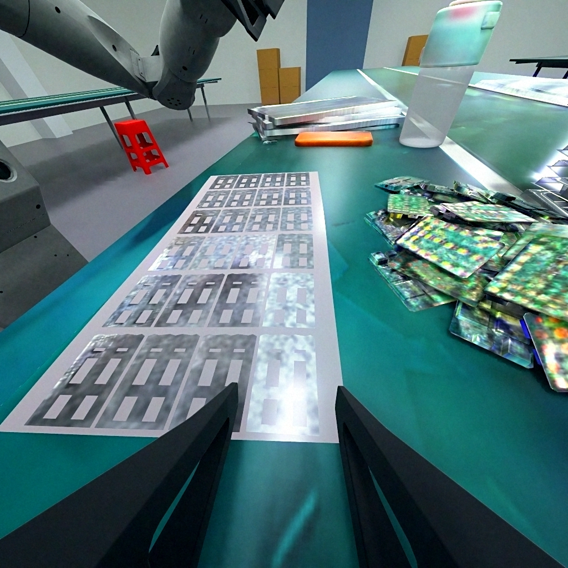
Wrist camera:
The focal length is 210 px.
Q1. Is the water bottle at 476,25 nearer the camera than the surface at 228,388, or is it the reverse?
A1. The surface at 228,388 is nearer the lens.

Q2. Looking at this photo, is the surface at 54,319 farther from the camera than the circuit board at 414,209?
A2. no

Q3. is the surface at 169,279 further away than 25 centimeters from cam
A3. no

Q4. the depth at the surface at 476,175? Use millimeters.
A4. The depth is 317 millimeters.

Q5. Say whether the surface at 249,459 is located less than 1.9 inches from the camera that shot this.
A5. no

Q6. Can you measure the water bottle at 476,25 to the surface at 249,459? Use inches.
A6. Looks like 23.0 inches.

